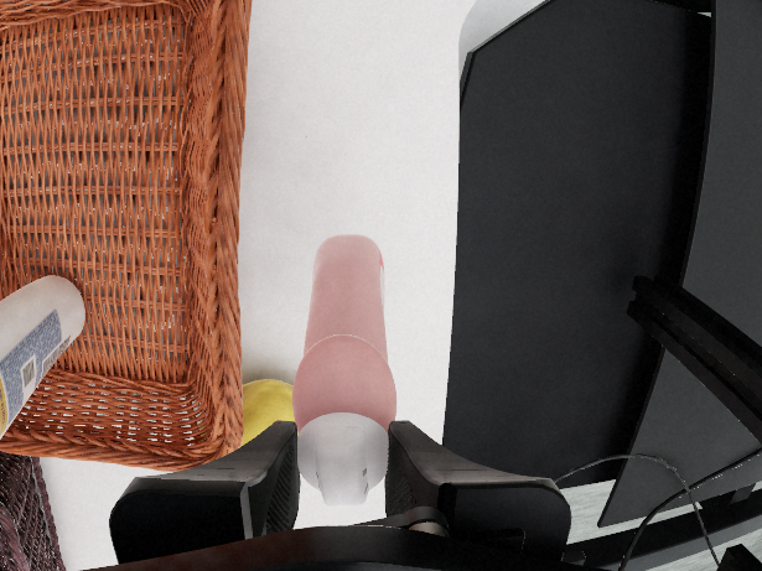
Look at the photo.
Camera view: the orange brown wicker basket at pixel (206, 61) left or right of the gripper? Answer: left
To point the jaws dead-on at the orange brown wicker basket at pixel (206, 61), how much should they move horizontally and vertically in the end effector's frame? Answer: 2.5in to the left; 5.7in up
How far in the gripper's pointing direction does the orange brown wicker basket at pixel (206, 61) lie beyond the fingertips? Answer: 3.6in
